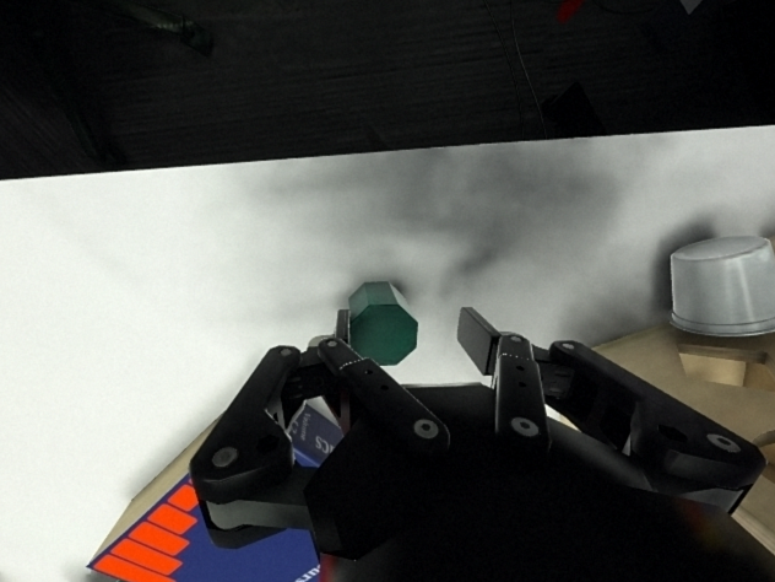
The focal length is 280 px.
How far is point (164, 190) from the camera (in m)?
0.158
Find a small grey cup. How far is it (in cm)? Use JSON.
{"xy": [746, 270], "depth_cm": 15.3}
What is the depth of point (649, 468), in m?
0.074
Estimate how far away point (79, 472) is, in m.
0.229
